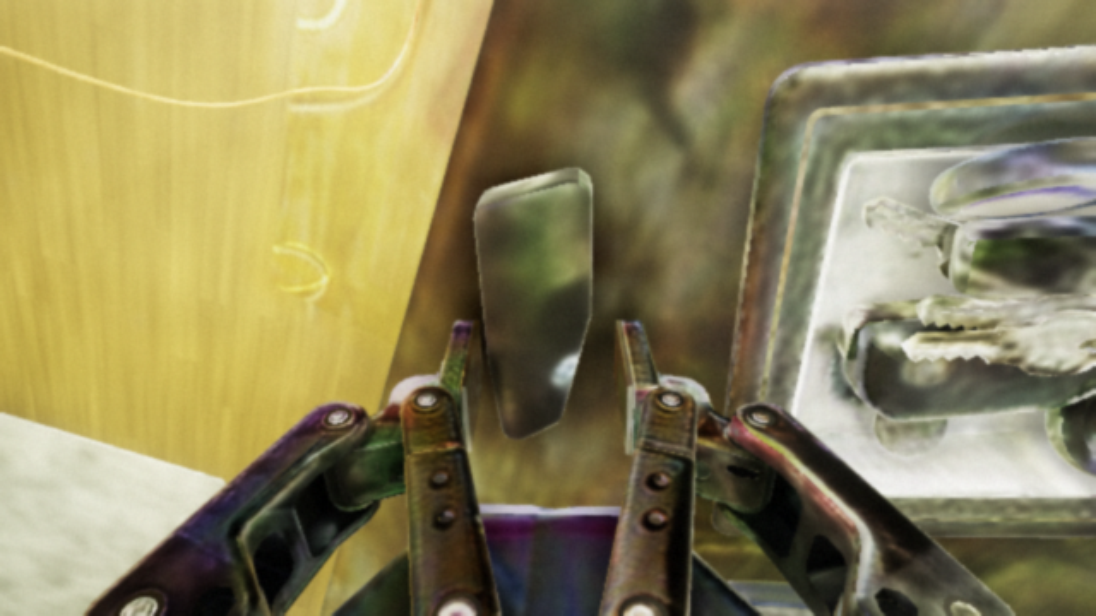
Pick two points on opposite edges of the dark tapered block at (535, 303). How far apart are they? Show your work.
Actual size ≈ 2.9 cm
Opposite edges: (482, 303), (590, 303)
Size in the image = 590 - 482 = 108 px
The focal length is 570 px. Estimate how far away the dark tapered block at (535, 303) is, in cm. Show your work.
Distance = focal length × actual size / size in the image = 570 × 2.9 / 108 = 15.3 cm
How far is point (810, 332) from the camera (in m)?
0.14
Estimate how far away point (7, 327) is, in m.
1.16
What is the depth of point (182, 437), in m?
1.29
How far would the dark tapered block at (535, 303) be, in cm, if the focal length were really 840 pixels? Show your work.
Distance = focal length × actual size / size in the image = 840 × 2.9 / 108 = 22.6 cm
